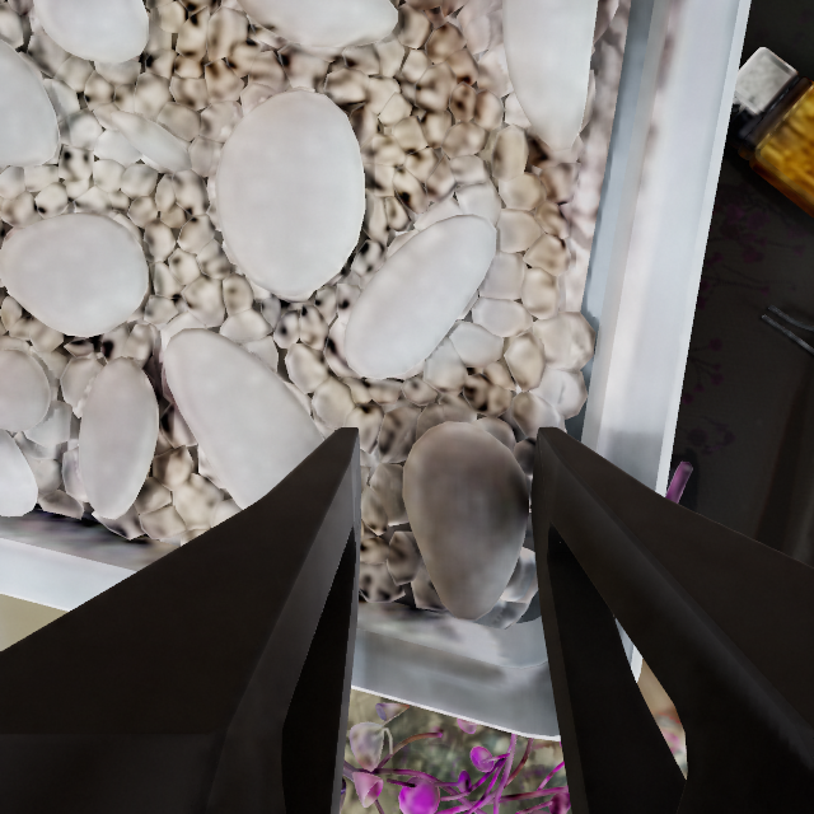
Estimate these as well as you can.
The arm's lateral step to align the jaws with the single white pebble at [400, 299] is 0.3 inches left.
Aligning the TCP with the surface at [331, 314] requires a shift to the left.
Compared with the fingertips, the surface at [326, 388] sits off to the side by 0.7 inches left.
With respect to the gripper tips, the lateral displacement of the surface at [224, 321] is 1.5 inches left.
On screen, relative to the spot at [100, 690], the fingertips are higher.
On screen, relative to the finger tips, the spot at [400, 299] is higher.
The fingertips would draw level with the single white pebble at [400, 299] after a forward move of 0.7 inches.
